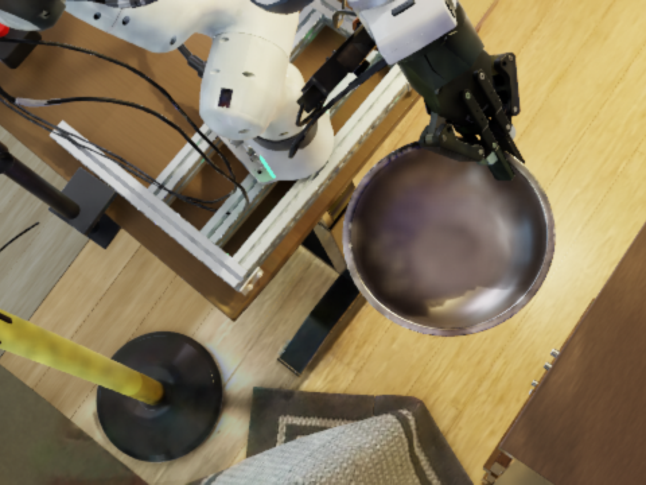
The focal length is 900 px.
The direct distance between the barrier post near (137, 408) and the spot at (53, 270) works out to 0.51 m.
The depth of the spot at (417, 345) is 2.34 m.
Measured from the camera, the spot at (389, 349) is 2.35 m away.
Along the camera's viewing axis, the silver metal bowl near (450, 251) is 0.91 m out.
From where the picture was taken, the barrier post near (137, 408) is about 2.34 m away.
